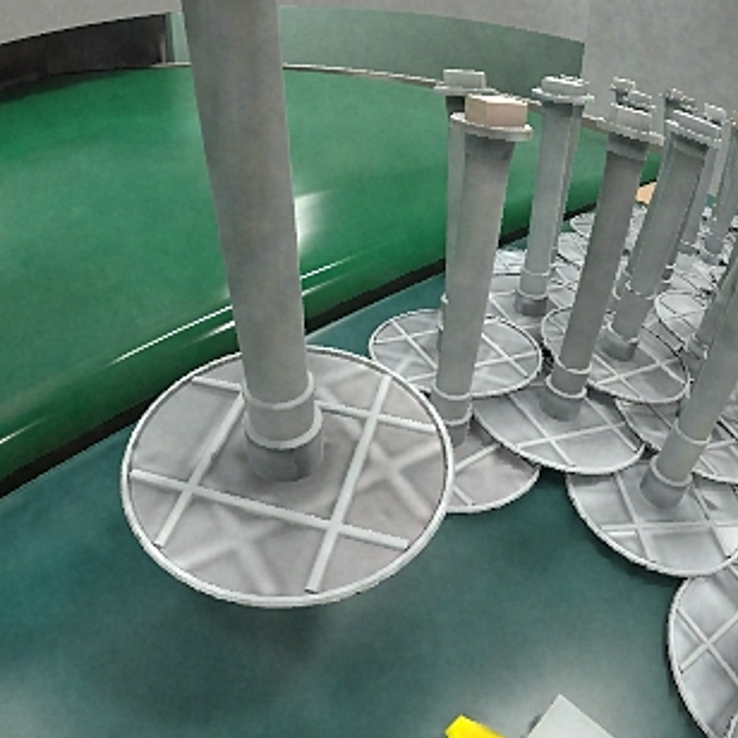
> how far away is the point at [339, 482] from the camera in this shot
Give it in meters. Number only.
0.149
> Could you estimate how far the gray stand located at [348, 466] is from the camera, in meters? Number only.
0.154
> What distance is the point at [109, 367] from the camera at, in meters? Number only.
0.256
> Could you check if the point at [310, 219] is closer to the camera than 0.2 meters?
nope
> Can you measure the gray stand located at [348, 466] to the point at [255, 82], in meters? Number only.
0.104
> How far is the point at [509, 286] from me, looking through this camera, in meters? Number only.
0.378
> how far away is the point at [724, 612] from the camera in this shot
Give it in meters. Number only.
0.181
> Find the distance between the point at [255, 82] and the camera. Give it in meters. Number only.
0.083
